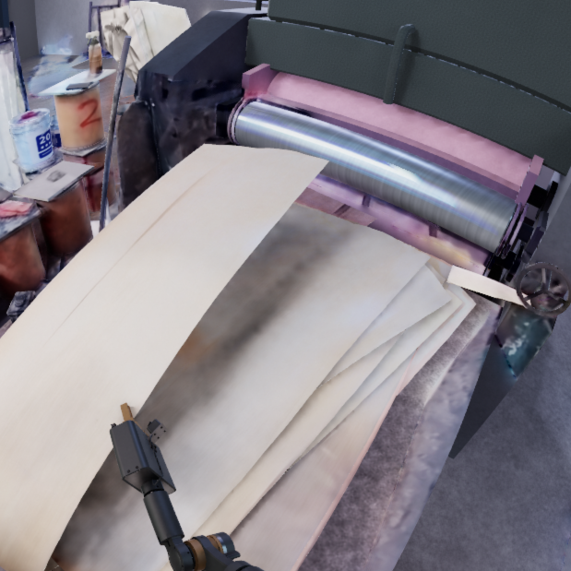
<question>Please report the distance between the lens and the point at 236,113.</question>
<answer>64 inches</answer>
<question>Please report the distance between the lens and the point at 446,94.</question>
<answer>52 inches</answer>
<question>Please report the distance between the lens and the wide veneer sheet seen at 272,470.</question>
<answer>31 inches</answer>
